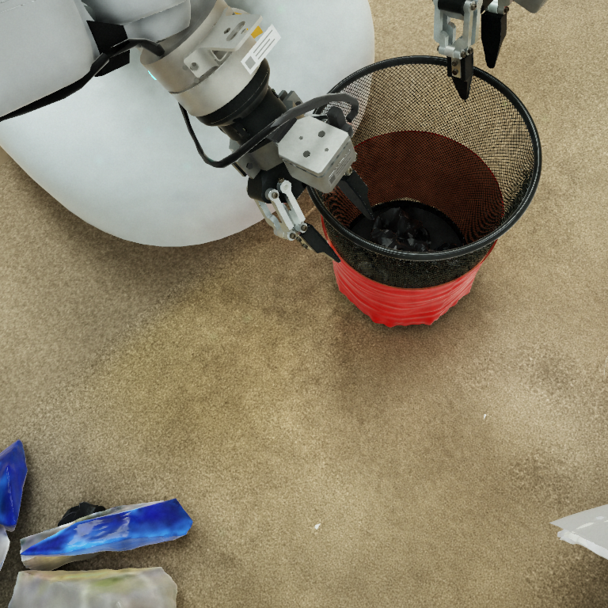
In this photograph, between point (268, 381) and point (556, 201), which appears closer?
point (268, 381)

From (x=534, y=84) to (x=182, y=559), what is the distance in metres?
0.836

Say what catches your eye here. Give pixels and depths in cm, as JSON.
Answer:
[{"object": "trash bin", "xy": [461, 172], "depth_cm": 81.4}, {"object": "white bag", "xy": [599, 535], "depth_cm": 51.8}]

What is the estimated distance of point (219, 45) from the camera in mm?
425

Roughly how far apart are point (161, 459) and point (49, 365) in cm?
20.9

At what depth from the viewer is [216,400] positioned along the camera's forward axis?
85.3 cm

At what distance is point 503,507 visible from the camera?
0.780 metres

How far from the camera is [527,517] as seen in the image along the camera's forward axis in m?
0.774

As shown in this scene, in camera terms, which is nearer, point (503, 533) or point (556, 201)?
point (503, 533)

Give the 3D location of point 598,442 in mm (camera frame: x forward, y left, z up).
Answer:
(798, -360, -170)

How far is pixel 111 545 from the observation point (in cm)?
72.3

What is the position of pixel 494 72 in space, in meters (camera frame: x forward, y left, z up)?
(1.004, -0.293, 0.356)

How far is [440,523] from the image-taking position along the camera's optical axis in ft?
2.556

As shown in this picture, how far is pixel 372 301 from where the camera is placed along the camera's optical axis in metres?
0.800

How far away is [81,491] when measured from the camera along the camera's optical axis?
0.825 metres

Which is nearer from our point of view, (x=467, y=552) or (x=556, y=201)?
(x=467, y=552)

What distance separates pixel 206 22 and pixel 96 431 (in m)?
0.578

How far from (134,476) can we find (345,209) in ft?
1.443
